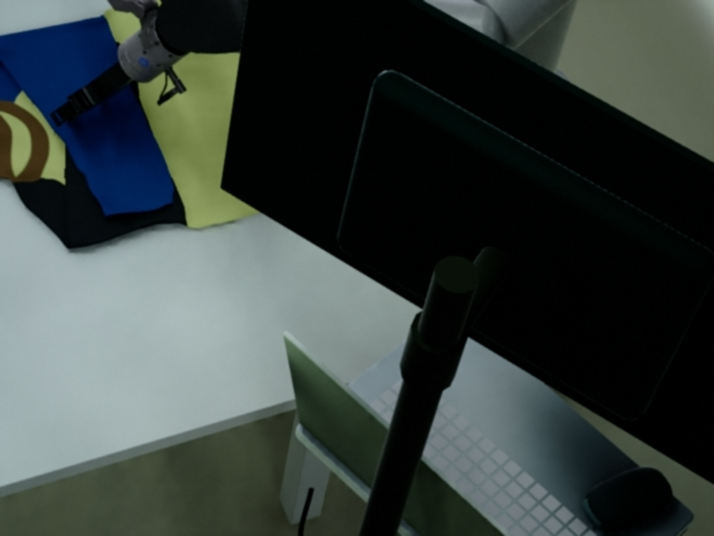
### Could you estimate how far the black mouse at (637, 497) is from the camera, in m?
2.00m

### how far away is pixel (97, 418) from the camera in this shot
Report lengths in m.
2.16m

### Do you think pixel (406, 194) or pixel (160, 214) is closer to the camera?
pixel (406, 194)

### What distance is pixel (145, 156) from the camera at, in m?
2.36m

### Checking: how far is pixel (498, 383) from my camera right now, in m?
2.10m

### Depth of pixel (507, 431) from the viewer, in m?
2.06m

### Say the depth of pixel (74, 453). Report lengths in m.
2.13m

